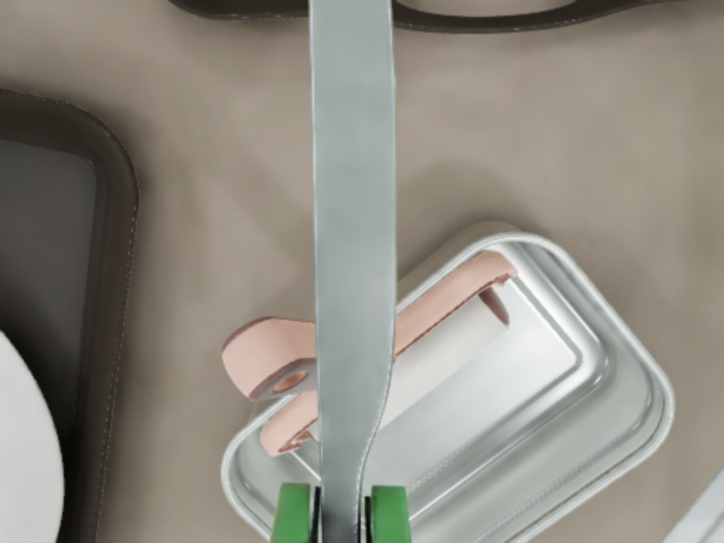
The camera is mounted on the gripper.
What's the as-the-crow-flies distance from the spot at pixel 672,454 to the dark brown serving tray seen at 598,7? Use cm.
23.7 centimetres
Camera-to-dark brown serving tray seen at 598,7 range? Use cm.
28.0 centimetres
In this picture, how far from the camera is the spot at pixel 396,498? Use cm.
14.5 centimetres
